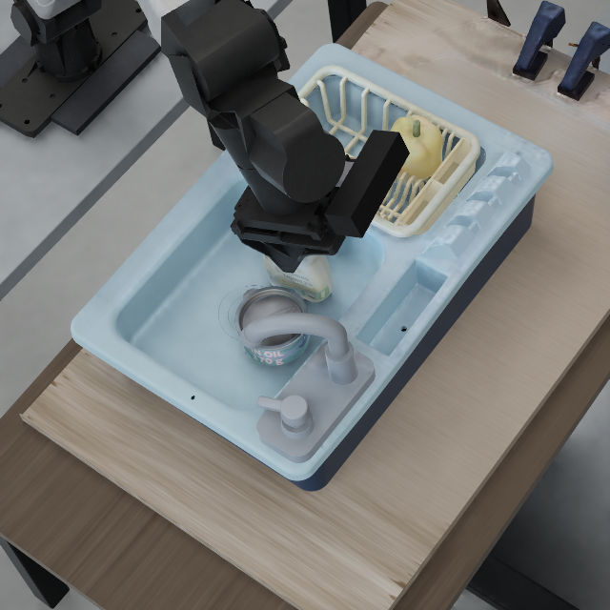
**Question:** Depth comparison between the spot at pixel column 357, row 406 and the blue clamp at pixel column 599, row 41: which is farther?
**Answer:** The blue clamp at pixel column 599, row 41 lies farther out.

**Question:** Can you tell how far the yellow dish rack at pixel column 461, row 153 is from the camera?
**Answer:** Depth: 1.44 meters.

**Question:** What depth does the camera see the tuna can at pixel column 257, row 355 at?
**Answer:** 1.37 meters or so.

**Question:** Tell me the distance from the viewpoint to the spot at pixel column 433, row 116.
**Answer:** The camera is 1.43 meters from the spot at pixel column 433, row 116.

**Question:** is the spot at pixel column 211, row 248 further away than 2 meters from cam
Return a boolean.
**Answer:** False

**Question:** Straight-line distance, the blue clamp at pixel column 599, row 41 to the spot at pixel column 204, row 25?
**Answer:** 0.51 meters or so.

